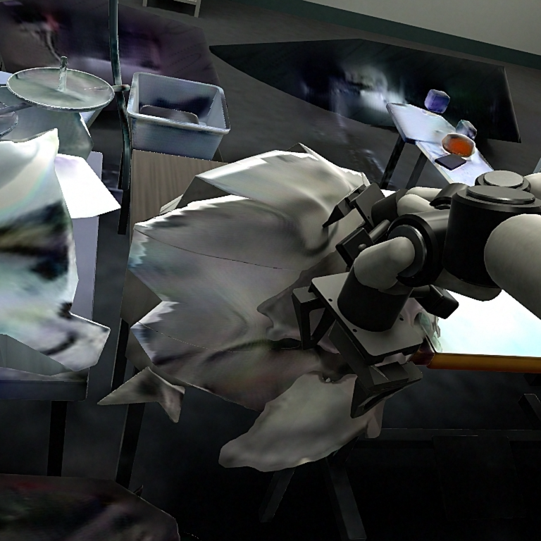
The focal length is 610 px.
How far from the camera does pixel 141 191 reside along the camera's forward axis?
1.177 metres

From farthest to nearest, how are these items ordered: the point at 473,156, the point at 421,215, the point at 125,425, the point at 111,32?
the point at 473,156 → the point at 125,425 → the point at 111,32 → the point at 421,215

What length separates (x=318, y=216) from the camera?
91.5 cm

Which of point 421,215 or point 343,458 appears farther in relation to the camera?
point 343,458

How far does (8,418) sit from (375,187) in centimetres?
116.2

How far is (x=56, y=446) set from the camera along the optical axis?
4.244 ft

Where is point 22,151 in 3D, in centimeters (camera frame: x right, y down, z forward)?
(-28.3, -13.6, 69.7)

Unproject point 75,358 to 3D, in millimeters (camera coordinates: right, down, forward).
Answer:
(-244, 110, 763)

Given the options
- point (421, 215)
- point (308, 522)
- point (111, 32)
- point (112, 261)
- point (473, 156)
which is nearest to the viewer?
point (421, 215)

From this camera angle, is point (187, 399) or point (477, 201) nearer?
point (477, 201)

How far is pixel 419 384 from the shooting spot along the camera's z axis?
203.2cm

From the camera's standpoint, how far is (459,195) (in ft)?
1.400

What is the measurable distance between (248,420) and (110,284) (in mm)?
677

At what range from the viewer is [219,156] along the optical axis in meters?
2.240

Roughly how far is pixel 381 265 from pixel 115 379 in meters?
1.314

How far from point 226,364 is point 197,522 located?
0.799 metres

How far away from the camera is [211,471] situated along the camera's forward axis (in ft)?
5.134

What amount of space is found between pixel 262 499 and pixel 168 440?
28.8cm

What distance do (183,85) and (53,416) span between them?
1488mm

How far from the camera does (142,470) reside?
4.980ft

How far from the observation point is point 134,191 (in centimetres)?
117.3

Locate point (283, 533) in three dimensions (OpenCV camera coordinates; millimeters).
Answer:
(32, 639, 1478)
